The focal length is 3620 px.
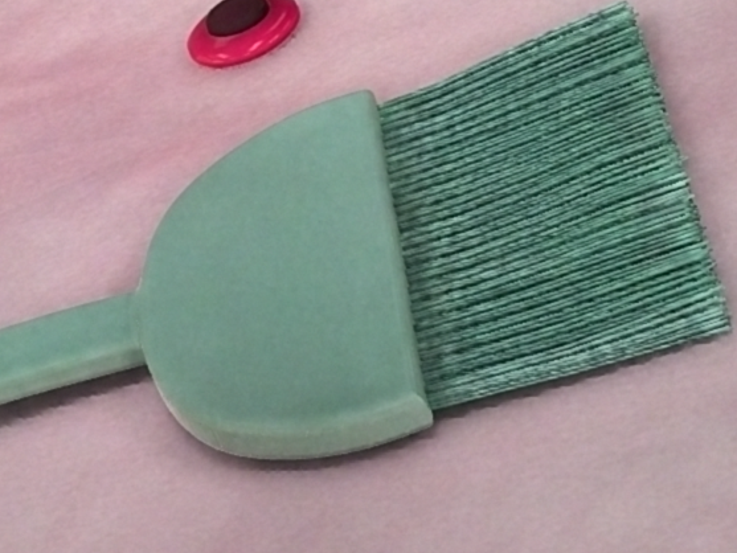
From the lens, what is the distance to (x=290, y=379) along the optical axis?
2.272 ft

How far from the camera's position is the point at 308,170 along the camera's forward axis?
754mm

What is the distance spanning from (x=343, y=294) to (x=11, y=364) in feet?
0.238

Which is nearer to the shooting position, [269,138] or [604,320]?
[604,320]

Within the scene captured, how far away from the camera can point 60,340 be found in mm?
734

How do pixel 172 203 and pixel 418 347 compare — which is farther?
pixel 172 203

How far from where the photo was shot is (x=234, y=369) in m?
0.701

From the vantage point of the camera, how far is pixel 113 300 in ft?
2.431

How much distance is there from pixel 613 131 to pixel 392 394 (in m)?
0.092

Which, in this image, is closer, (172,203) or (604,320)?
(604,320)

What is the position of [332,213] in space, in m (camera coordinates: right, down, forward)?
(-0.007, -0.013, 0.736)

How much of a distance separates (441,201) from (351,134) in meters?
0.032

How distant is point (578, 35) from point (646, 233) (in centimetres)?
8.1

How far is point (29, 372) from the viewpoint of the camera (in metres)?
0.731

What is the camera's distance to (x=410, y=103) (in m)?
0.772

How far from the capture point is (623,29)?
773 millimetres

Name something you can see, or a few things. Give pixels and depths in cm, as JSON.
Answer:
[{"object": "green brush", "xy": [310, 279], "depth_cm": 71.9}]

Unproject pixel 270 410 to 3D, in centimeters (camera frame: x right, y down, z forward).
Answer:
(-1.9, 2.5, 68.7)
